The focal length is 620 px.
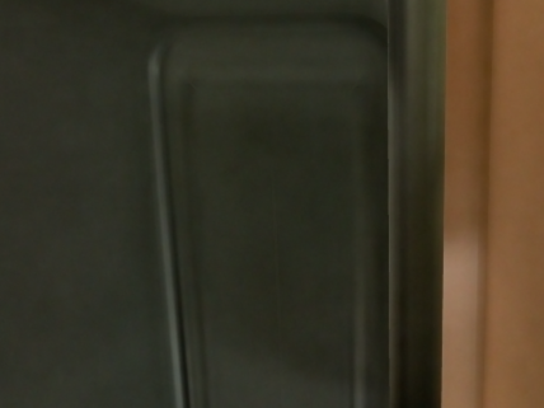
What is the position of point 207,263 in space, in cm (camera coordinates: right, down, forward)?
(-1.8, 1.8, 19.7)

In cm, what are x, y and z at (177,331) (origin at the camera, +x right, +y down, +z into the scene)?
(-2.9, 4.1, 21.1)

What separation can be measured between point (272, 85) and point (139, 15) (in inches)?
1.62

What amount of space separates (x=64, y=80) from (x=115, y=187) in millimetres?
33

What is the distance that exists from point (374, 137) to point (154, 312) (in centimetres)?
9.3

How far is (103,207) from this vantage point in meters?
0.190

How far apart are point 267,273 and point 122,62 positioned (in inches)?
2.87

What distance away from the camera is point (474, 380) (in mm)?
253

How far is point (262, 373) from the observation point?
0.195 metres

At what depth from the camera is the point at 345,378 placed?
7.07 inches

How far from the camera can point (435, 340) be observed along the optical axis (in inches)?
4.01

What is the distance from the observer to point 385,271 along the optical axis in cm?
16.6

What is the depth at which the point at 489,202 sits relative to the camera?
229 millimetres

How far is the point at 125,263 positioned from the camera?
0.647ft

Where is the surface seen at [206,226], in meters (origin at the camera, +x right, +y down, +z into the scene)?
(-0.018, 0.007, 0.194)

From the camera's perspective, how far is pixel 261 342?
193 millimetres

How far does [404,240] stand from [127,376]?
0.131 meters
